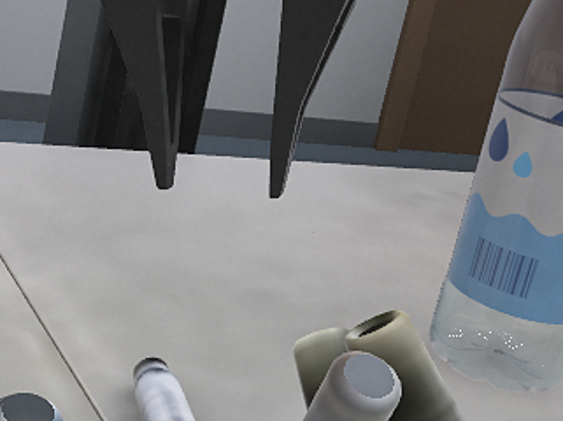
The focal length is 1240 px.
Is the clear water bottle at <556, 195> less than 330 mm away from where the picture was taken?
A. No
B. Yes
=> A.
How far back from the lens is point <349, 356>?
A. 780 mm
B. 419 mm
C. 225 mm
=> C.
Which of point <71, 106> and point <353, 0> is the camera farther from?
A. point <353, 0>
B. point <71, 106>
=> B.
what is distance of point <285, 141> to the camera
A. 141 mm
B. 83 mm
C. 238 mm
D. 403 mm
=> D.
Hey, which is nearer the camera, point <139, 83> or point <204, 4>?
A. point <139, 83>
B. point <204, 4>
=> A.
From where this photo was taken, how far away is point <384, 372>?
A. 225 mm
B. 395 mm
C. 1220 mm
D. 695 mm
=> A.
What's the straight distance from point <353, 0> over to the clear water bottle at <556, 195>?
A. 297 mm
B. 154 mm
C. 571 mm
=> B.
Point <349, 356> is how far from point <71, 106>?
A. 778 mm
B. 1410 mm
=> A.
